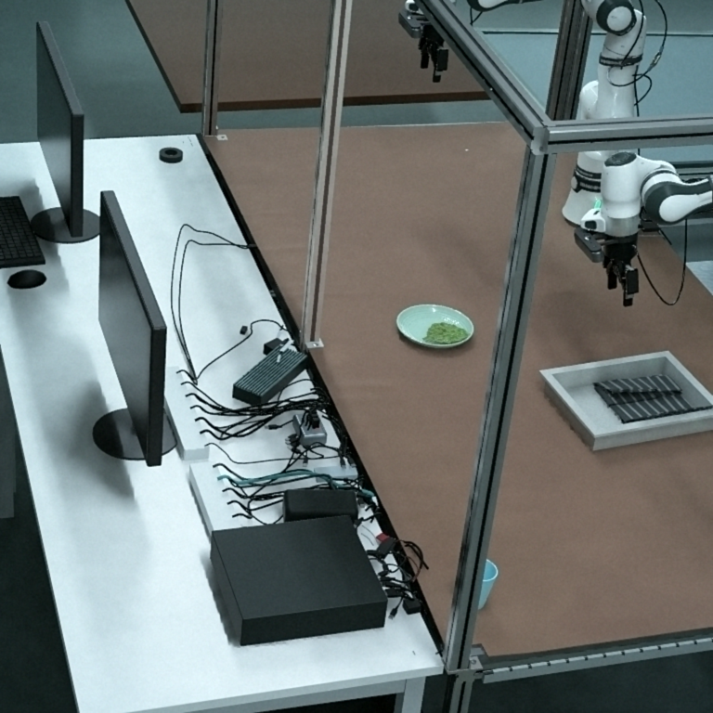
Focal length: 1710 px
what depth is point x=39, y=252 at
Roughly 14.9 ft from the viewpoint.
Tell me how far into the scene the lettuce at x=434, y=330 sits, measured from the camera.
Looks like 14.4 ft.
Judging by depth only, is point x=32, y=163 nearer to the viewer than point x=348, y=596?
No
What is the distance between the camera and the tub at x=567, y=381?
Maybe 13.9 ft.
Which one is deeper in the image, point x=681, y=436 or point x=174, y=210?
Point x=174, y=210 is deeper.
